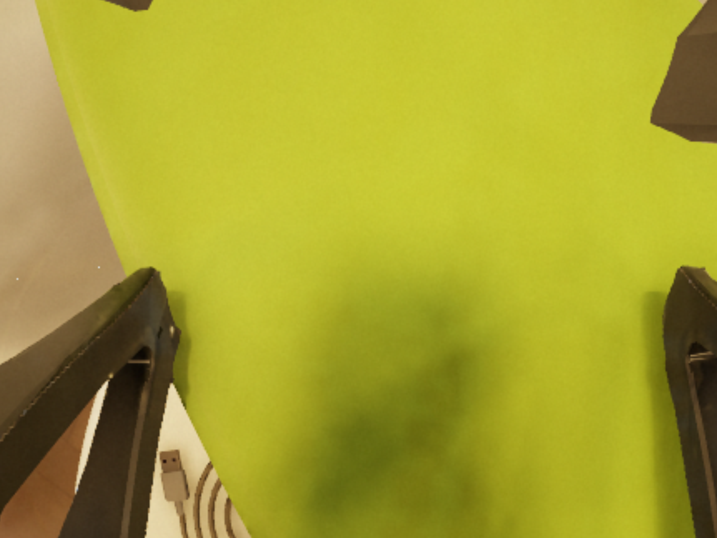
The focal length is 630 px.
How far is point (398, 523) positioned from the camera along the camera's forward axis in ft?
0.36

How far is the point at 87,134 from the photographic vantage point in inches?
5.31

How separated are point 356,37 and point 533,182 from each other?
5.2 cm

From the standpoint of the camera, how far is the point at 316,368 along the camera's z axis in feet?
0.39

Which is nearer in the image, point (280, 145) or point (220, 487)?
point (280, 145)

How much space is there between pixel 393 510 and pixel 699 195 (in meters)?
0.09

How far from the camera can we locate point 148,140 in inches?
5.23

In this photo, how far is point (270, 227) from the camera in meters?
0.13

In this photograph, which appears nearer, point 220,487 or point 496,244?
point 496,244

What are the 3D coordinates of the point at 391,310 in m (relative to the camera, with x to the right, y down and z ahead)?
(0.006, 0.008, 0.121)

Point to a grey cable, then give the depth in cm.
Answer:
[173, 470], 35.2 cm

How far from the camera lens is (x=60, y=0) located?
146 mm

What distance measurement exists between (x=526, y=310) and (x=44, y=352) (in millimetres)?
86

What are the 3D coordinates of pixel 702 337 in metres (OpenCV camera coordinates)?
(0.056, 0.012, 0.092)

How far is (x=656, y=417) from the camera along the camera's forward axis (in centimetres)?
11.2

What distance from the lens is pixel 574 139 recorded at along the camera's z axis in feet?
0.42

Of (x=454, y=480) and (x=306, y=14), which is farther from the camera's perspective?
(x=306, y=14)

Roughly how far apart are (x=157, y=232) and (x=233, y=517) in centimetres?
27.4
